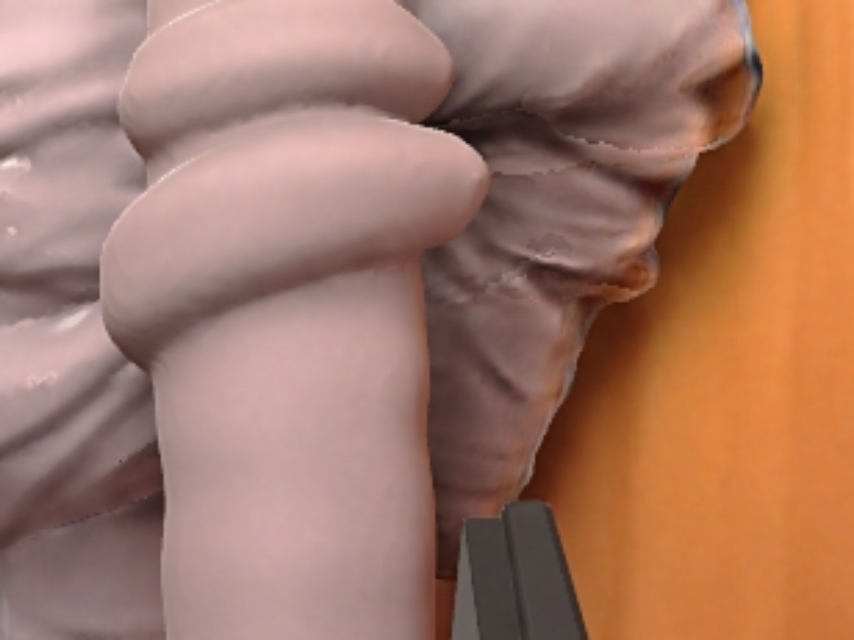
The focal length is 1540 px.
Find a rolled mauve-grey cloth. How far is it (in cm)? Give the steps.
Pixel: (320, 477)
Edge pixels: (102, 248), (423, 283)
Apparent span = sqrt((423 - 102)**2 + (283 - 248)**2) = 323 px
True span ~ 3.7 cm
Distance = focal length * true span / apparent span = 1540 * 3.7 / 323 = 17.6 cm
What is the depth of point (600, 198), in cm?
19.9
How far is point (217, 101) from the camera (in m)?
0.17
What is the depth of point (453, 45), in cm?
18.9
